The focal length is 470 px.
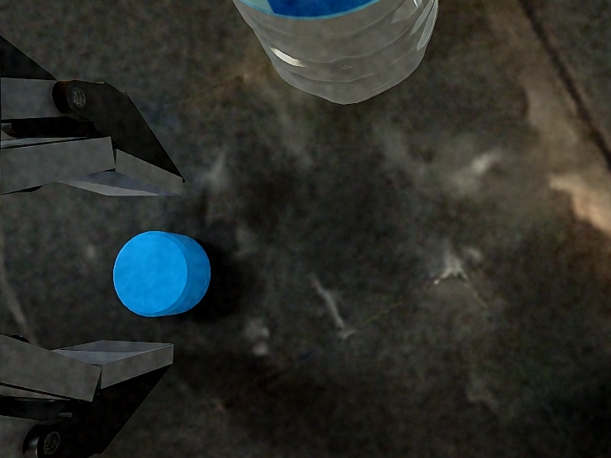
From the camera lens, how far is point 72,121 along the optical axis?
12.6cm

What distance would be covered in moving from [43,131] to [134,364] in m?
0.067

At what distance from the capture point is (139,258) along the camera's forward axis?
16.7 centimetres

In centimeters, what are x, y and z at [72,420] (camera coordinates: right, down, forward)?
(-5.3, 4.4, 11.3)

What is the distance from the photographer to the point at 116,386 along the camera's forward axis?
0.129 m

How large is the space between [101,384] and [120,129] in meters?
0.066

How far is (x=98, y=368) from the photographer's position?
0.121m

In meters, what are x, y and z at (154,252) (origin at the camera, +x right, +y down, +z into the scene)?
(-0.051, 0.008, 0.166)

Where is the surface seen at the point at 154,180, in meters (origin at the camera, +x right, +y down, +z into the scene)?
(-0.045, -0.015, 0.146)

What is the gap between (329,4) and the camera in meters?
0.106

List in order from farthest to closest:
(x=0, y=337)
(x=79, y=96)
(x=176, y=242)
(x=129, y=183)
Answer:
1. (x=176, y=242)
2. (x=129, y=183)
3. (x=79, y=96)
4. (x=0, y=337)

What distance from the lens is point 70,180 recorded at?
14.2 cm

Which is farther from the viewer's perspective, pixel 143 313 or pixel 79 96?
pixel 143 313

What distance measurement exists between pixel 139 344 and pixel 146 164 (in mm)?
58

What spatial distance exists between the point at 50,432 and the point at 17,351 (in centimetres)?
2.2

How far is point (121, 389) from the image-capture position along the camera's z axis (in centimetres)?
13.1

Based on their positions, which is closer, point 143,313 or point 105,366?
point 105,366

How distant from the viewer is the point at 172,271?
0.164 m

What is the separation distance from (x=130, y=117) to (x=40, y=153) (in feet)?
0.117

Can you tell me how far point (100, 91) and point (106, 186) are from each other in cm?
3.7

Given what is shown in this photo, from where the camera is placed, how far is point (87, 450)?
11.8cm

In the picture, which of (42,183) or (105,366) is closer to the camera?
(42,183)

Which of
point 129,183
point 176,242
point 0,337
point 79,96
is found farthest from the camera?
point 176,242
